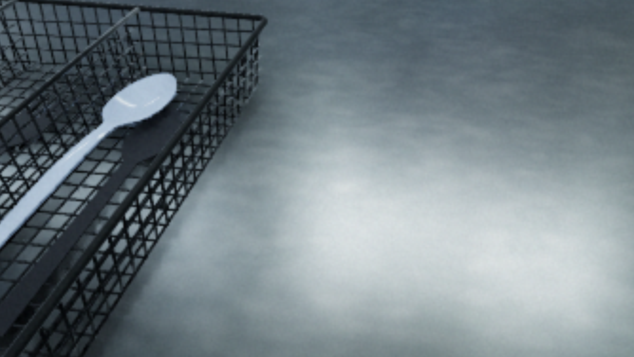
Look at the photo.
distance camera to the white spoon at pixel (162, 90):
13.9in
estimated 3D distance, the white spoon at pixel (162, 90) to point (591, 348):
11.0in
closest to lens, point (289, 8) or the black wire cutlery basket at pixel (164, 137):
The black wire cutlery basket at pixel (164, 137)
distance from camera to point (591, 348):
8.1in
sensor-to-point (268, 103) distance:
13.7in
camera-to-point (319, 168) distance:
11.8in
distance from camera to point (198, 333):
9.3in
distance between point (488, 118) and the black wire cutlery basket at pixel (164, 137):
7.5in
